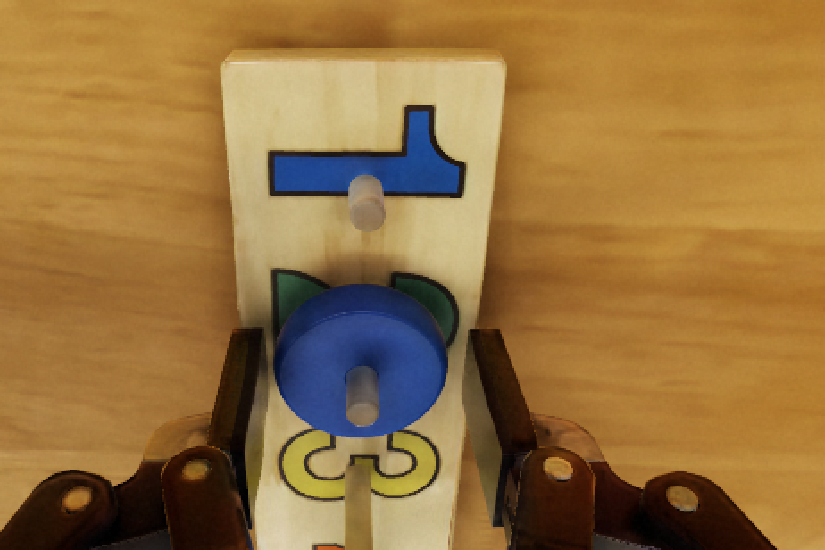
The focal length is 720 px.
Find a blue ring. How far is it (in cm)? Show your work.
Position in the image: (308, 365)
Edge pixels: (273, 360), (448, 360)
Span in pixels = 448 - 273 = 175 px
Actual span ≈ 3.7 cm
Distance = focal length * actual span / span in pixels = 720 * 3.7 / 175 = 15.2 cm
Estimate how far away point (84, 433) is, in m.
0.195
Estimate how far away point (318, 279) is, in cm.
15.6
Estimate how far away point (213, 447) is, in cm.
12.6
